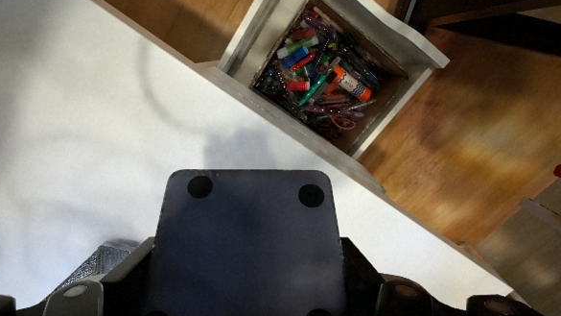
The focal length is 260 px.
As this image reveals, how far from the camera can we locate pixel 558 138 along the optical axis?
107.1cm

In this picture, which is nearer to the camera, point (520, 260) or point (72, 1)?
point (72, 1)

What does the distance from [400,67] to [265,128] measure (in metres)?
0.383

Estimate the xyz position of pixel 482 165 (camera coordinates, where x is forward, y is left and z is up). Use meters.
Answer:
(1.088, -0.789, -0.033)

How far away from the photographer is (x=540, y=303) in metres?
1.409

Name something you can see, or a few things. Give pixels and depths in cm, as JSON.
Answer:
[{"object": "white container", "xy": [286, 5], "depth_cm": 51.9}, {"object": "pen", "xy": [321, 77], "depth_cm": 50.1}, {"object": "big glue stick", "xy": [354, 85], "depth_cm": 52.5}]

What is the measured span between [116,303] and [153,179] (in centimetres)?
15.9

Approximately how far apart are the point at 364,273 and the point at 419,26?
82.7 cm

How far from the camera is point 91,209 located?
0.722ft

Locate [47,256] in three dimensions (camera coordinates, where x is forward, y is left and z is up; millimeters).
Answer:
(234, 229, -97)

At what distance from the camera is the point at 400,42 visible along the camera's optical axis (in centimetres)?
47.9

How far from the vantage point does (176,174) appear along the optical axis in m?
0.105

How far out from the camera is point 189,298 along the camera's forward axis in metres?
0.080

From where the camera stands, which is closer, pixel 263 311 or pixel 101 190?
pixel 263 311

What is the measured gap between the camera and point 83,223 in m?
0.224

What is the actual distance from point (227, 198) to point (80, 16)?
17.4 cm

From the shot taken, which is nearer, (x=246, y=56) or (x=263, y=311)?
(x=263, y=311)

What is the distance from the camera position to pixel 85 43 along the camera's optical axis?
0.570 feet
